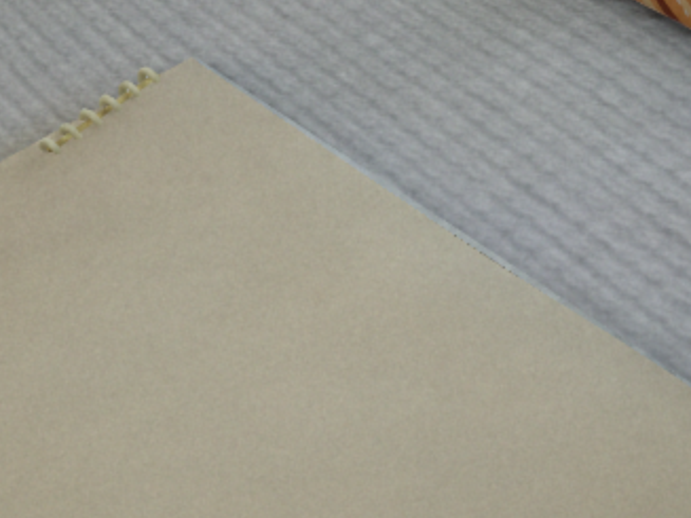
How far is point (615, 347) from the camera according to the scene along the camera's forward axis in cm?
52.1

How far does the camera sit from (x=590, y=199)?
584 mm

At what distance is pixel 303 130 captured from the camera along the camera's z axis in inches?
24.62

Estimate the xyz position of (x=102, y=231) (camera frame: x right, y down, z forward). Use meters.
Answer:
(-0.069, -0.008, 0.604)

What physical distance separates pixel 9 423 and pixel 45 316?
0.044m

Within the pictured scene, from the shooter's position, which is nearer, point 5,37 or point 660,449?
point 660,449

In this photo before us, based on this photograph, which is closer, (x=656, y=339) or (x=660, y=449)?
(x=660, y=449)

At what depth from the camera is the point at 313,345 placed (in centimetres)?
54.6

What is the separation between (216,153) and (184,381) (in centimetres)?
10.1

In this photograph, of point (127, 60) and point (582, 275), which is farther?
point (127, 60)

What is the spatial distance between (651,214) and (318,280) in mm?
92

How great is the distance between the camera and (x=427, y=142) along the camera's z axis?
61.9 centimetres

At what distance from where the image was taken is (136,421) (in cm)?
53.4

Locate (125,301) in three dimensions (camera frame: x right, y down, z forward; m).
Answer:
(-0.060, 0.012, 0.575)

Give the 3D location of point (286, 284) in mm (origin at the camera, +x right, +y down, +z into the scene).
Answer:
(-16, 7, 568)

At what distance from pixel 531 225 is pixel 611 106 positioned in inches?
2.22

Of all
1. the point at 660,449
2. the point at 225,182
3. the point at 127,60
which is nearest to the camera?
the point at 660,449

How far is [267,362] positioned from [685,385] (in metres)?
0.107

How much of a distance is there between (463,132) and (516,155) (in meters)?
0.021

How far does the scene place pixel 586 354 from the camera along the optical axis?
522 millimetres

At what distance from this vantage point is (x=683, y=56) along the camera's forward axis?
2.062ft

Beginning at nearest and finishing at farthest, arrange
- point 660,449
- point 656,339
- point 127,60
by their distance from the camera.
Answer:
point 660,449
point 656,339
point 127,60

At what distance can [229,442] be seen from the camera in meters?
0.522
